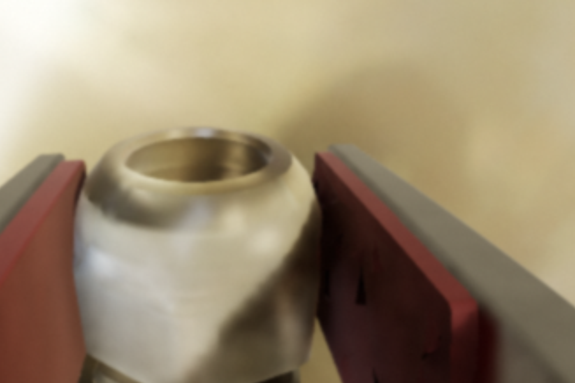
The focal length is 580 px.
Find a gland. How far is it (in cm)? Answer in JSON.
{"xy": [220, 325], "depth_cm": 5.7}
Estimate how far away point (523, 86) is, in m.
0.082
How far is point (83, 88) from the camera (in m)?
0.096
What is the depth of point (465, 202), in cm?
9.2
